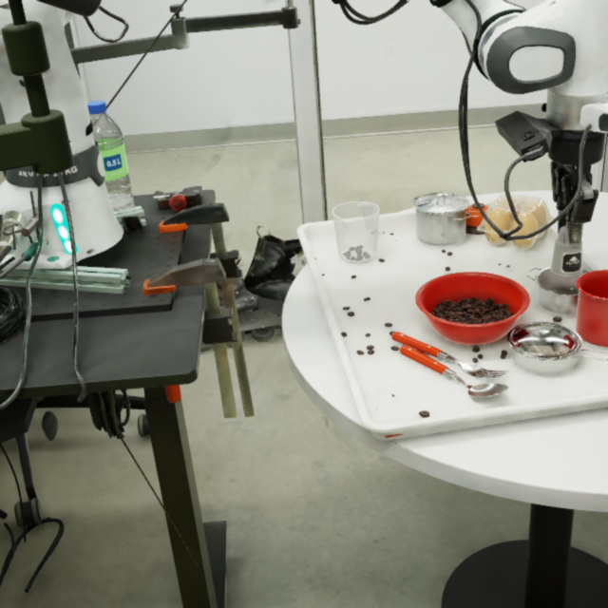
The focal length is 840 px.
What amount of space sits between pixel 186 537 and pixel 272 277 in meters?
1.390

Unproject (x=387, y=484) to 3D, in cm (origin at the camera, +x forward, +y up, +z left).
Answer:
(204.7, -43.9, -20.2)

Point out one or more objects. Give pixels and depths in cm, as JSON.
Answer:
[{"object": "black chair", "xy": [32, 514], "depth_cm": 198.1}, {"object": "red bowl", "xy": [453, 284], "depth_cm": 129.7}, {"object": "fork", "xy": [441, 354], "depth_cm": 119.0}, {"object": "grey shaker", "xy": [564, 263], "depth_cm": 125.4}, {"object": "steel pot", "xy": [455, 223], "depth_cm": 149.3}]

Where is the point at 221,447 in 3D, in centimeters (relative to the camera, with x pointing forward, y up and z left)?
(221.8, -37.8, 21.6)

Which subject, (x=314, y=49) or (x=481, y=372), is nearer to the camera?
(x=481, y=372)

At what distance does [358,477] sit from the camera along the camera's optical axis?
2.078 m

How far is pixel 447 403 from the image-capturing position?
3.619 ft

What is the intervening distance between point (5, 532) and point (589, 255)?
145.5 cm

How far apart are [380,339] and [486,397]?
20.6 cm

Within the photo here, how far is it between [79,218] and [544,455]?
26.76 inches

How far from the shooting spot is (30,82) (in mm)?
542

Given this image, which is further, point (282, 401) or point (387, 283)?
point (282, 401)

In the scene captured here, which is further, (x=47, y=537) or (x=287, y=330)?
(x=47, y=537)

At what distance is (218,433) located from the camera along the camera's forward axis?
2273mm

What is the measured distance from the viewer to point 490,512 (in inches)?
76.38

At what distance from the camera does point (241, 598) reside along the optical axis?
177.0 cm

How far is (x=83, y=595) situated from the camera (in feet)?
5.936

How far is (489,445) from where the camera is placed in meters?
1.030
